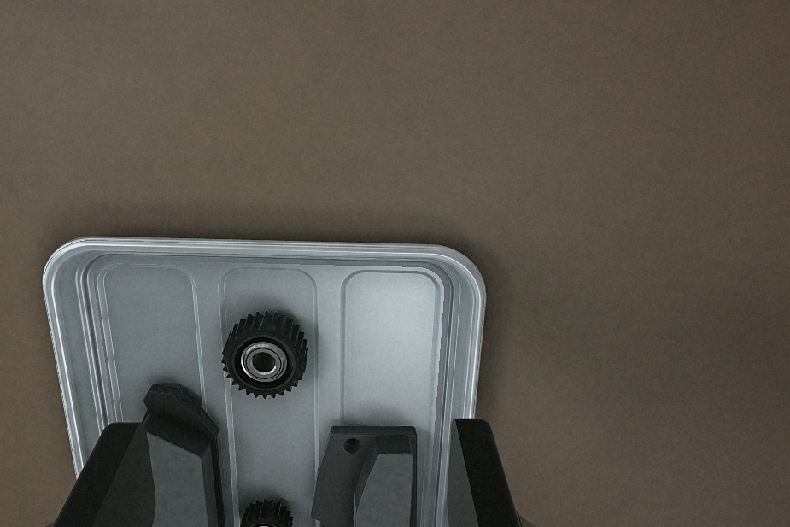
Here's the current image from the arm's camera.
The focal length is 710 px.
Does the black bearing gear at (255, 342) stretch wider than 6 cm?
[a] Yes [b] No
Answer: b
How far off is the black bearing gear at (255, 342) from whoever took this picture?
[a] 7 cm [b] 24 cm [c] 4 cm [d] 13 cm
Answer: b
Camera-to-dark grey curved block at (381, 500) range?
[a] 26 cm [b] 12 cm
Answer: a
